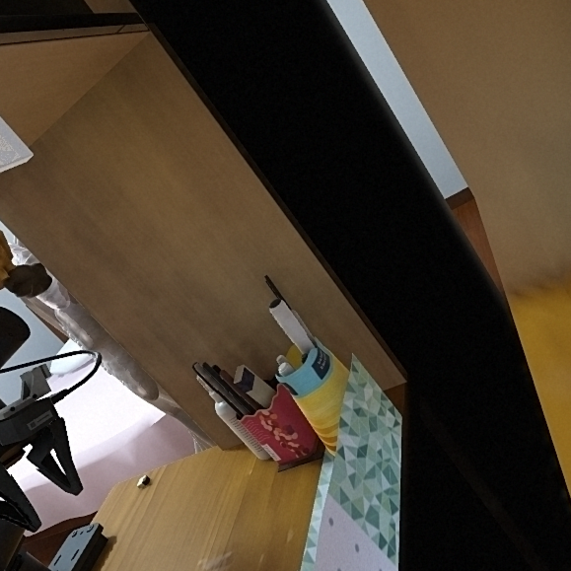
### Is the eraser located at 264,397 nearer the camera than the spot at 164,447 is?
yes

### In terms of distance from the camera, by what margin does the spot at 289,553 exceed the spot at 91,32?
0.08 m

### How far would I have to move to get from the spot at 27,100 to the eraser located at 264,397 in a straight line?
0.36 m

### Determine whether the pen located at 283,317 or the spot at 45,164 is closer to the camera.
the pen located at 283,317

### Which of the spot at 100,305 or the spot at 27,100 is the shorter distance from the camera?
the spot at 27,100

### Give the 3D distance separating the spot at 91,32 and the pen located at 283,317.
0.29 m

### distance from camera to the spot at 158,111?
0.45 m

